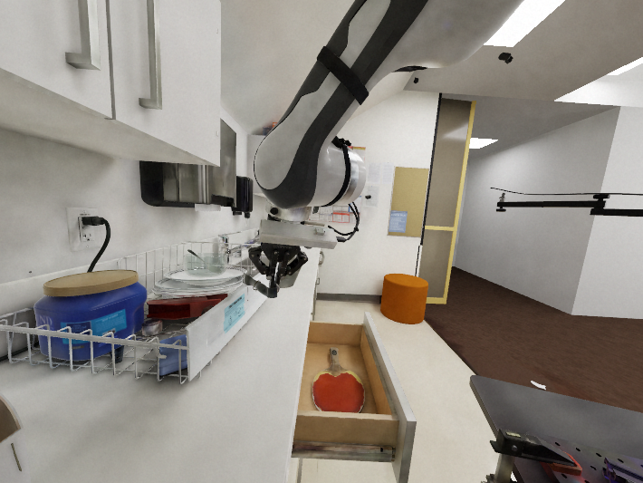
**The red table tennis paddle located at (329, 397) — depth?
1: 1130 millimeters
2: 574 millimeters**
2

**Let me know the depth of the cabinet door located at (177, 90).
1: 320 millimeters
2: 702 millimeters
3: 474 millimeters**
3

**How far away from the viewer does the drawer located at (388, 411) sit?
1: 59 millimeters
2: 234 millimeters
3: 117 millimeters
4: 467 millimeters**
4

**Checking: how far is the glass bowl located at (198, 264) from my camera right now?
1: 491 millimeters
2: 736 millimeters
3: 327 millimeters**
2

